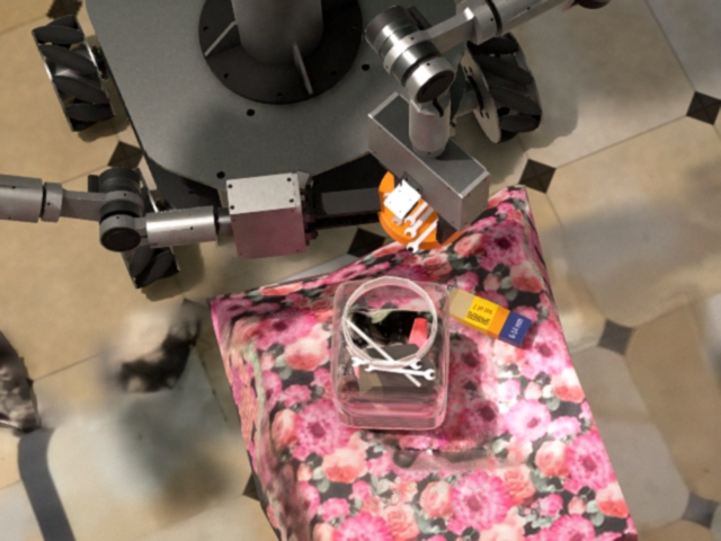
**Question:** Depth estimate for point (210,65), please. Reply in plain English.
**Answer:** About 2.91 metres from the camera.

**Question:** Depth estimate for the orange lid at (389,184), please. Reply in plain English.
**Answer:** About 2.28 metres from the camera.

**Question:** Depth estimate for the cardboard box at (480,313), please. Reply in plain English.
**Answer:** About 2.44 metres from the camera.

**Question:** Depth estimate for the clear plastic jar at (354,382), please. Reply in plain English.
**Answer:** About 2.23 metres from the camera.

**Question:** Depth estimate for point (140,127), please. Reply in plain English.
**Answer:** About 2.89 metres from the camera.

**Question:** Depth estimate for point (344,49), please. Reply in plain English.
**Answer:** About 2.91 metres from the camera.

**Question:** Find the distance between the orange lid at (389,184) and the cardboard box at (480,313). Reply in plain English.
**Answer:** Estimated: 0.25 metres.

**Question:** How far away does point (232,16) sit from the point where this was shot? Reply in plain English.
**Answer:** 2.94 metres from the camera.

